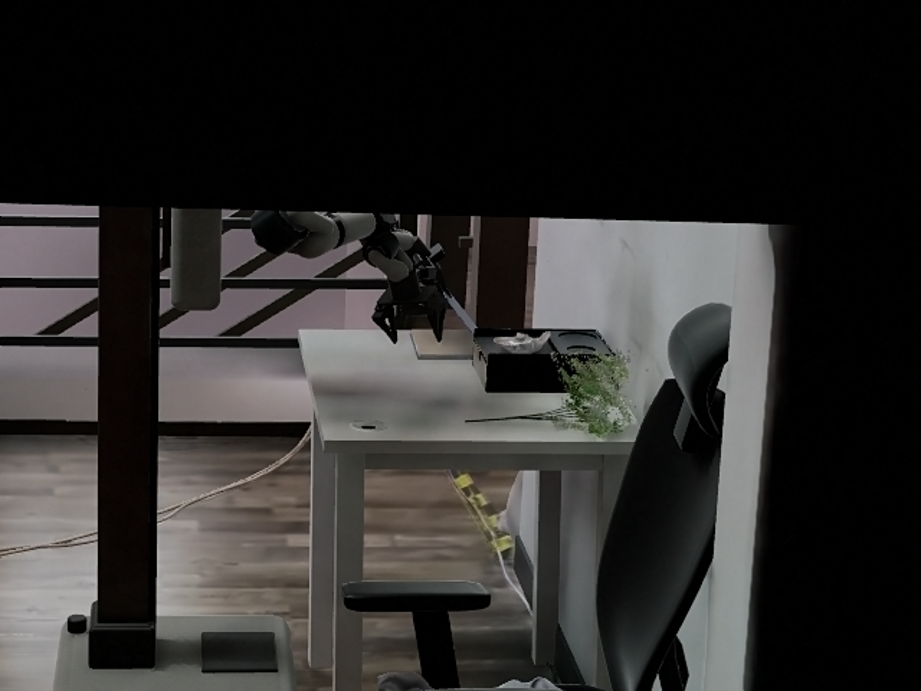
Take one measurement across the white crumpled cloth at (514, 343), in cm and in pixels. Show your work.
Physical size ≈ 9.6 cm
Edge pixels: (496, 343), (543, 343)
Size in pixels = 543 - 496 = 47 px
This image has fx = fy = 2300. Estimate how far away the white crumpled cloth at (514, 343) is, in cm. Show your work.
Depth = focal length * physical size / size in pixels = 2300 * 9.6 / 47 = 469.8 cm
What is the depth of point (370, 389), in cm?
447.6
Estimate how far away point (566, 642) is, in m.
5.016
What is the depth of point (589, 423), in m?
4.312
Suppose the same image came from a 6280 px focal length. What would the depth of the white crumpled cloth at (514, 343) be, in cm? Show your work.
Depth = focal length * physical size / size in pixels = 6280 * 9.6 / 47 = 1282.7 cm
